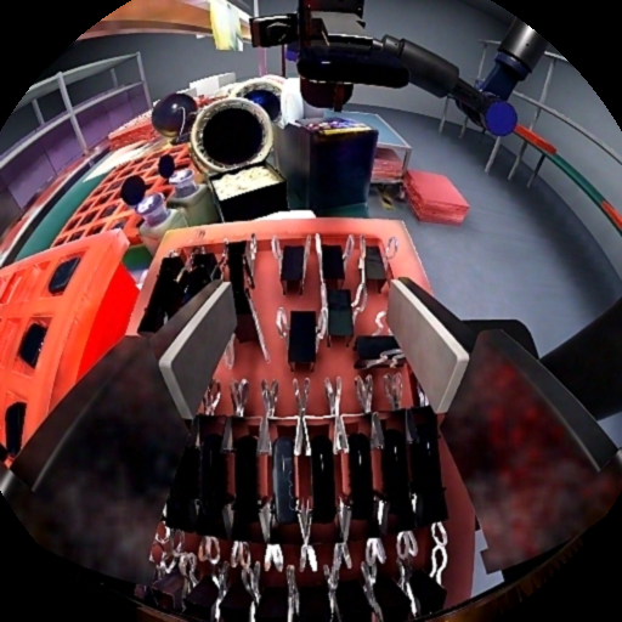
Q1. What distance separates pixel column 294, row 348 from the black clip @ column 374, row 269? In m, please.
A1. It's about 0.079 metres.

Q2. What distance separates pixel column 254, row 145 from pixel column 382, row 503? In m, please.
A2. It's about 0.482 metres.

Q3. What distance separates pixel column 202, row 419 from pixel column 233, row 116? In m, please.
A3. It's about 0.435 metres.

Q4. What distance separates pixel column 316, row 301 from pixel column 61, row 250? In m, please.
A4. It's about 0.267 metres.

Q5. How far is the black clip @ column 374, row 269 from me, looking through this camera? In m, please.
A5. I'd say 0.165 metres.

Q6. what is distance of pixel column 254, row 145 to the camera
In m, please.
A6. Depth: 0.357 metres.

